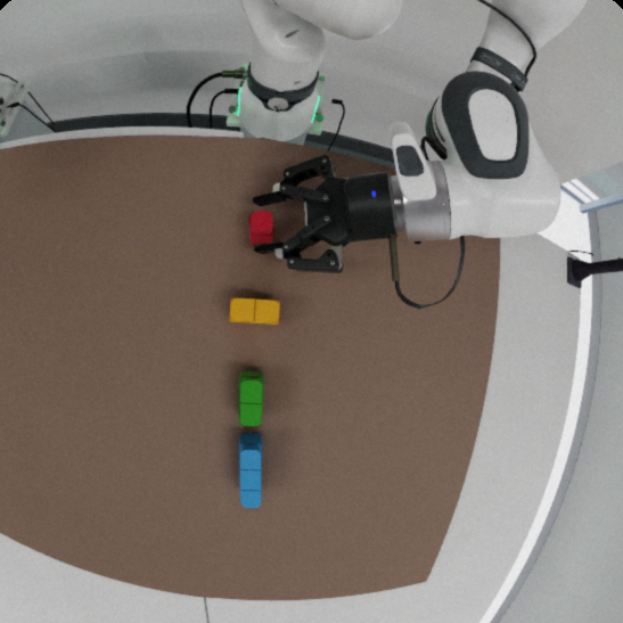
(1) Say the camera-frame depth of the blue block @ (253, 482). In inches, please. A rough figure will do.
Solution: The z-distance from the camera to the blue block @ (253, 482) is 14 inches.
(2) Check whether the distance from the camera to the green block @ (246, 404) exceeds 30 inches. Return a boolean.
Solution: False
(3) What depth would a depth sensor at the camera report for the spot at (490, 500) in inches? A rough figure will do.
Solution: Relative to the camera, the spot at (490, 500) sits at a depth of 19 inches.
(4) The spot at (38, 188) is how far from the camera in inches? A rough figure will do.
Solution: The camera is separated from the spot at (38, 188) by 14 inches.
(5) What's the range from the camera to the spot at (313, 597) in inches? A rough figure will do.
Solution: Looking through the camera, the spot at (313, 597) is about 16 inches away.
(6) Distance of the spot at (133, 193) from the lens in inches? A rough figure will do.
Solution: The estimated depth of the spot at (133, 193) from the camera is 15 inches.
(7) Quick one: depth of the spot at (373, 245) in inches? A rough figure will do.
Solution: The spot at (373, 245) has a depth from the camera of 18 inches.
